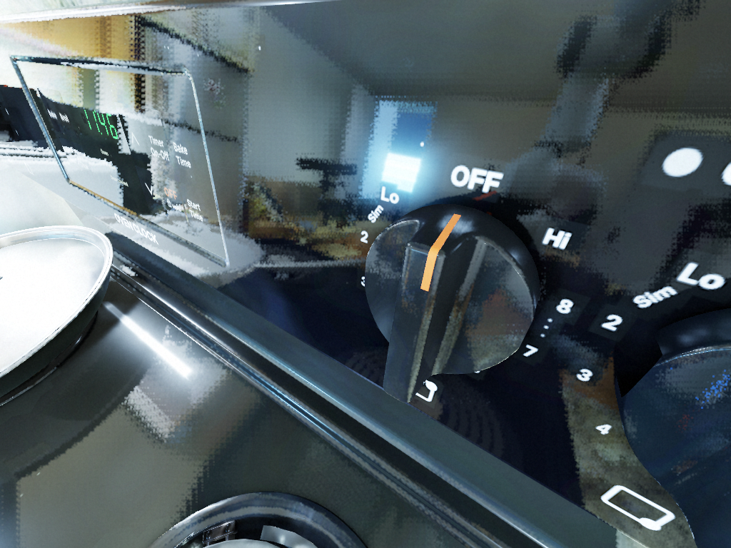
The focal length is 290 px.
Q: Is the start time button at pixel (194, 203) in excess of 30 cm from the lens? Return a boolean.
A: False
Q: Is the pan lid at pixel (36, 306) in excess of 50 cm from the lens? Return a boolean.
A: False
Q: Is the stove control panel at pixel (99, 91) in excess of 30 cm from the lens? Return a boolean.
A: False
Q: Is the dark panel at pixel (49, 106) in excess of 40 cm from the lens? Return a boolean.
A: False
Q: Is the surface at (304, 422) in excess of 10 cm from the lens? Return a boolean.
A: True
Q: Is the stove knob at pixel (452, 256) in excess of 3 cm from the lens? Return a boolean.
A: True
